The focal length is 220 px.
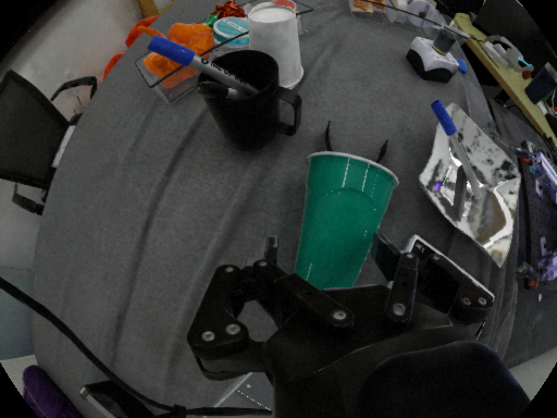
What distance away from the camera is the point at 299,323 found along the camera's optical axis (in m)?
0.08

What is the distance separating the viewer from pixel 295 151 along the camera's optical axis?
27.4cm

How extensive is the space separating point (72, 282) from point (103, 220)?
13.7 cm

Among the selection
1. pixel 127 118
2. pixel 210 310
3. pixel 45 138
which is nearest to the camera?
pixel 210 310

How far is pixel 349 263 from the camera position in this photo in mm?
175

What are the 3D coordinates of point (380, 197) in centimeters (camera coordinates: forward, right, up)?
(17.3, 8.7, 1.0)

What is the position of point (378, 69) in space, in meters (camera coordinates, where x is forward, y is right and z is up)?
(0.312, 0.180, 0.253)

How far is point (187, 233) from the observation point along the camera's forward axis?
0.832ft

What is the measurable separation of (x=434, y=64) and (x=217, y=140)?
0.40 meters

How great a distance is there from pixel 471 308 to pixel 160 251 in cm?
30.2

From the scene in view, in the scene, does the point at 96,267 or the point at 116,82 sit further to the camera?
the point at 116,82

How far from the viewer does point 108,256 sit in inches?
9.80

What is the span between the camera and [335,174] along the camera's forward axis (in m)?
0.18

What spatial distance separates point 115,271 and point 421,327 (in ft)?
1.12

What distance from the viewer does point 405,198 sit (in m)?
0.25

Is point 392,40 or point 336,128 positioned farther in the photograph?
point 392,40

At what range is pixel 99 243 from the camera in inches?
10.03

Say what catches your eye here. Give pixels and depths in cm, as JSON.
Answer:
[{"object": "marker pen", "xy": [242, 87], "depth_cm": 21.3}, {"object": "green cup", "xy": [345, 196], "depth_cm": 17.3}, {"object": "black mug", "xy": [260, 112], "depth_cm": 20.1}]
